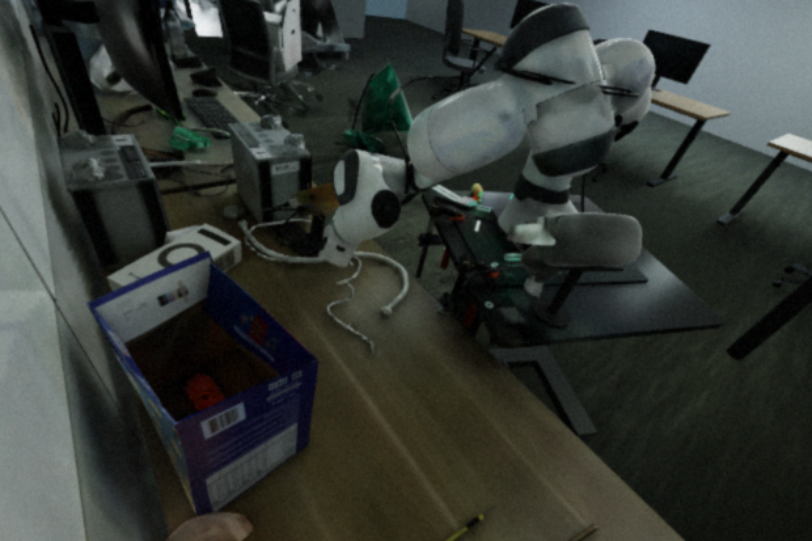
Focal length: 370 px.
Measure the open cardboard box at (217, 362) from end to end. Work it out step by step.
Actual span ≈ 33.4 cm
Opposite edges: (168, 267), (273, 470)
Span in pixels = √((273 - 168)² + (470 - 267)²) = 229 px
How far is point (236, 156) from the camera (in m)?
1.03
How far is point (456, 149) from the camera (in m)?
0.50
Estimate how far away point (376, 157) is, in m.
0.73
